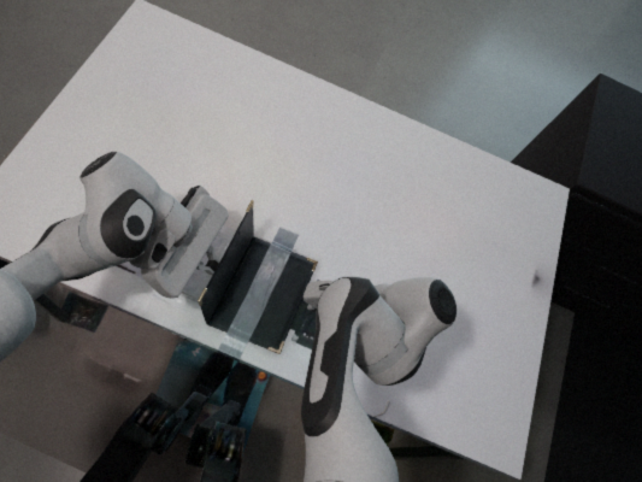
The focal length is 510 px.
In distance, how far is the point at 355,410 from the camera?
60.0 centimetres

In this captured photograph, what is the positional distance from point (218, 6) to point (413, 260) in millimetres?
1802

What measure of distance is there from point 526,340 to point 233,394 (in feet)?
3.065

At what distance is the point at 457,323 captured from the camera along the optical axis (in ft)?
3.870

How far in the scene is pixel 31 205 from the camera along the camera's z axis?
1087 mm

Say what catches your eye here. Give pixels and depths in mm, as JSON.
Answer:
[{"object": "black rectangular cover", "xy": [293, 278], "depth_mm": 1137}]

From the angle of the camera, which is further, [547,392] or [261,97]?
[547,392]

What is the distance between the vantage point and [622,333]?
2.062 metres

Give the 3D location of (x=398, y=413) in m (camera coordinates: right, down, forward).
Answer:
(0.162, 0.364, 1.069)

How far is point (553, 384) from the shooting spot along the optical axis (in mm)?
1978

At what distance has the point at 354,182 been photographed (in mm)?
1277

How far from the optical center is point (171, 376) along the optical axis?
166.8 centimetres

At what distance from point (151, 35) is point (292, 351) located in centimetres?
90.3

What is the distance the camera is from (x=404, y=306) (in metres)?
0.775

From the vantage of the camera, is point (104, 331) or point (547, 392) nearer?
point (104, 331)

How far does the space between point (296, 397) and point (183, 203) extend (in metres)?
1.059

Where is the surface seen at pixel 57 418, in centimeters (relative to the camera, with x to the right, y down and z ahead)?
(-83.1, 56.0, 158.7)

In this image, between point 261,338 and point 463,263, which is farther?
point 463,263
